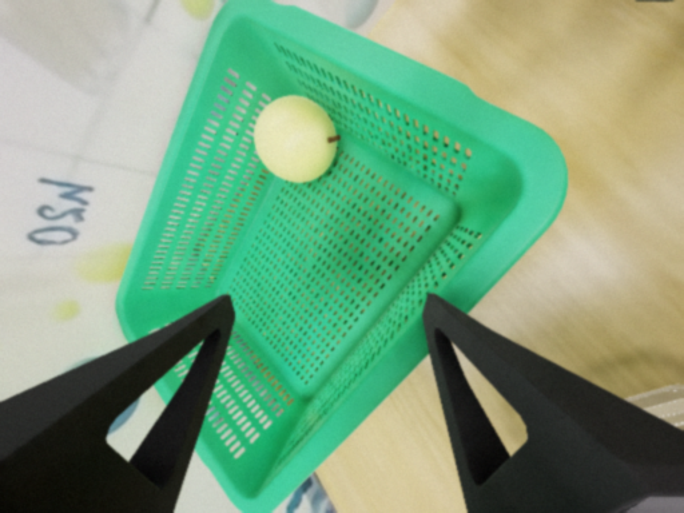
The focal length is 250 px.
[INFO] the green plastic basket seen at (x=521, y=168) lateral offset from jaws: 8.9 centimeters right.
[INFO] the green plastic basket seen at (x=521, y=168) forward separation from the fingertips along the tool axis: 3.4 centimeters.
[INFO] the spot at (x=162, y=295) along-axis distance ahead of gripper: 14.2 centimeters.
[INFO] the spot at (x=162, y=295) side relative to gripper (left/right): Left.
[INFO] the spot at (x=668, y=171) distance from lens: 16.7 centimeters.
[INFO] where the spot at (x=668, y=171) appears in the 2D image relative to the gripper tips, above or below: Above.
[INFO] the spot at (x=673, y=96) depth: 16.4 centimeters.
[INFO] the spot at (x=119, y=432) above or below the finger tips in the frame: Below.
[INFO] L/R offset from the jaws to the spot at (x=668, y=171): 22.5 centimeters right.
